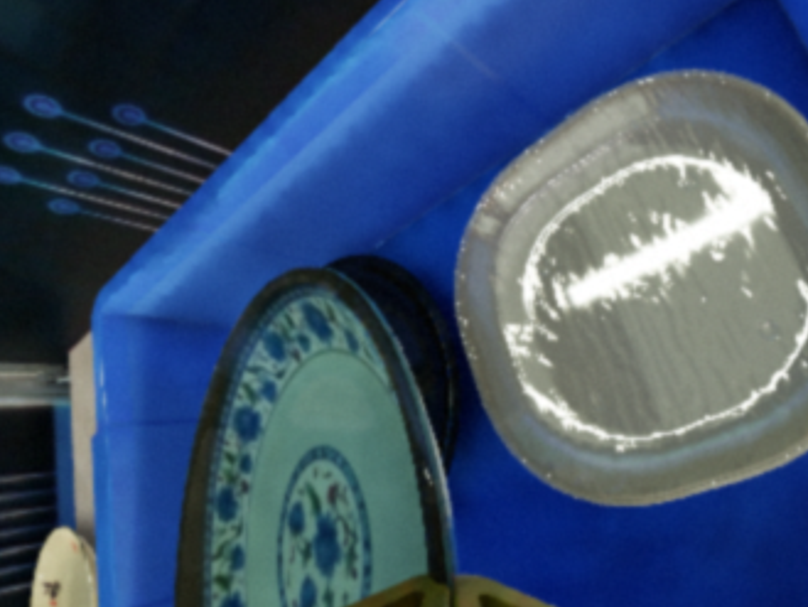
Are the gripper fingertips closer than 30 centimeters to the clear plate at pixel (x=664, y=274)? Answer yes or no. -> yes
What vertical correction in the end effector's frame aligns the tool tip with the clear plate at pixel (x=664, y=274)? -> 2.2 centimeters up
